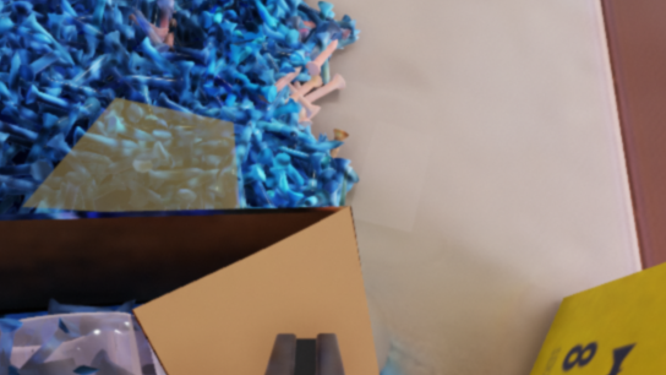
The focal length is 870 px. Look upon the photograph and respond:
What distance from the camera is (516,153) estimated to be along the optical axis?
1.330 feet

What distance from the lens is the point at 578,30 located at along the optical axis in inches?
17.62

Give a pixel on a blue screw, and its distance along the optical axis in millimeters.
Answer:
(33, 158), 310 millimeters

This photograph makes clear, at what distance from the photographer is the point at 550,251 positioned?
0.393 metres

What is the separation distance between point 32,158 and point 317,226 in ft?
0.422

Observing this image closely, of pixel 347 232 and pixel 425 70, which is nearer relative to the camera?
pixel 347 232

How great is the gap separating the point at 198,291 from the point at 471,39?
0.250 meters

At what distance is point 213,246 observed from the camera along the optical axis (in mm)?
264

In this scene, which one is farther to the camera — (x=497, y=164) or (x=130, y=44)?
(x=497, y=164)

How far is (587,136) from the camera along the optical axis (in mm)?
424

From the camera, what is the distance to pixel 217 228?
0.798ft

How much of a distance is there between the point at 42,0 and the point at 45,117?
52 millimetres

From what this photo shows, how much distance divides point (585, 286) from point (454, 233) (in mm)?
67

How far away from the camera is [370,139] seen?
1.249 feet

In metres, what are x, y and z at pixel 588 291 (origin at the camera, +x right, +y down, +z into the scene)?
(0.108, 0.044, 0.369)

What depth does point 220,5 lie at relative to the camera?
14.30 inches

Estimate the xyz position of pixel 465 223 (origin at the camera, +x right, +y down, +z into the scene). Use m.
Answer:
(0.058, 0.016, 0.382)

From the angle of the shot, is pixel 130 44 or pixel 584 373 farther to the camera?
pixel 130 44
